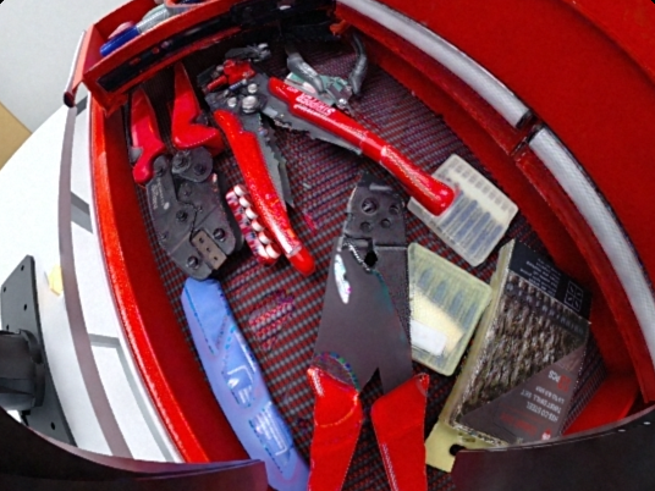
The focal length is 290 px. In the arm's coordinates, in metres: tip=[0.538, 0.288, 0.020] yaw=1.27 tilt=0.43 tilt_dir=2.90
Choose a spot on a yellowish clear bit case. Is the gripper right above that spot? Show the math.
Yellowish clear bit case: pixel (452, 324)
Going straight down, the gripper lands at: (355, 441)
Gap right in the image ≈ 0.047 m
Gap up in the image ≈ 0.051 m
Image right, in the arm's axes = (cos(yaw), sin(yaw)) = (cos(1.27), sin(1.27)) = (0.296, 0.955)
Image up, in the arm's axes = (-sin(yaw), cos(yaw)) = (-0.955, 0.296)
Move = gap right × image right + gap up × image up = 0.047 × (0.296, 0.955) + 0.051 × (-0.955, 0.296) = (-0.035, 0.060) m
Target = tip + move = (0.538, 0.288) + (-0.035, 0.060) = (0.503, 0.348) m
Distance to move = √((-0.035)² + 0.060²) = 0.069 m
Lined up (within 0.02 m)? 0.069 ≥ 0.02, so no
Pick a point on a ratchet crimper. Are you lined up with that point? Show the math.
Ratchet crimper: pixel (185, 210)
Going straight down, the gripper lands at: (355, 441)
Gap right in the image ≈ -0.091 m
Gap up in the image ≈ 0.112 m
Image right, in the arm's axes = (cos(yaw), sin(yaw)) = (cos(1.27), sin(1.27)) = (0.296, 0.955)
Image up, in the arm's axes = (-sin(yaw), cos(yaw)) = (-0.955, 0.296)
Move = gap right × image right + gap up × image up = -0.091 × (0.296, 0.955) + 0.112 × (-0.955, 0.296) = (-0.134, -0.054) m
Target = tip + move = (0.538, 0.288) + (-0.134, -0.054) = (0.404, 0.234) m
Distance to move = √((-0.134)² + (-0.054)²) = 0.144 m
Lined up (within 0.02 m)? 0.144 ≥ 0.02, so no
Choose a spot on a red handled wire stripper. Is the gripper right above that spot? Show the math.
Red handled wire stripper: pixel (329, 126)
Going straight down, the gripper lands at: (355, 441)
Gap right in the image ≈ -0.012 m
Gap up in the image ≈ 0.163 m
Image right, in the arm's axes = (cos(yaw), sin(yaw)) = (cos(1.27), sin(1.27)) = (0.296, 0.955)
Image up, in the arm's axes = (-sin(yaw), cos(yaw)) = (-0.955, 0.296)
Move = gap right × image right + gap up × image up = -0.012 × (0.296, 0.955) + 0.163 × (-0.955, 0.296) = (-0.159, 0.037) m
Target = tip + move = (0.538, 0.288) + (-0.159, 0.037) = (0.379, 0.325) m
Distance to move = √((-0.159)² + 0.037²) = 0.163 m
Lined up (within 0.02 m)? 0.163 ≥ 0.02, so no
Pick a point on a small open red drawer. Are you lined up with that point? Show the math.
Small open red drawer: pixel (166, 37)
Going straight down, the gripper lands at: (355, 441)
Gap right in the image ≈ -0.119 m
Gap up in the image ≈ 0.224 m
Image right, in the arm's axes = (cos(yaw), sin(yaw)) = (cos(1.27), sin(1.27)) = (0.296, 0.955)
Image up, in the arm's axes = (-sin(yaw), cos(yaw)) = (-0.955, 0.296)
Move = gap right × image right + gap up × image up = -0.119 × (0.296, 0.955) + 0.224 × (-0.955, 0.296) = (-0.249, -0.047) m
Target = tip + move = (0.538, 0.288) + (-0.249, -0.047) = (0.289, 0.241) m
Distance to move = √((-0.249)² + (-0.047)²) = 0.253 m
Lined up (within 0.02 m)? 0.253 ≥ 0.02, so no
